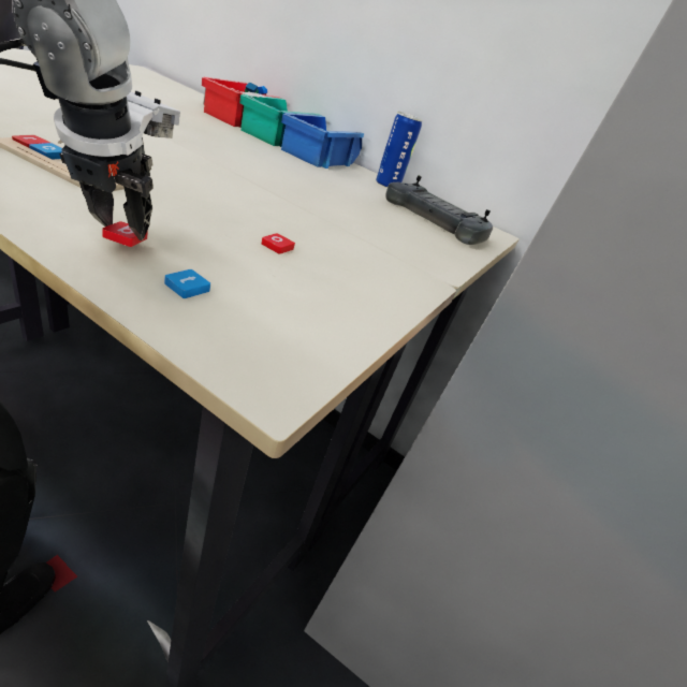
the red bin located at (229, 97) or point (400, 217) nearer camera: Point (400, 217).
farther from lens, the green bin located at (265, 126) or point (515, 499): The green bin located at (265, 126).
the blue bin located at (313, 147) distance from lens: 93 centimeters.
estimated depth of the blue drink can located at (393, 158): 93 centimeters.
point (439, 389) distance from viewpoint: 118 centimeters.
camera range to point (93, 253): 44 centimeters.
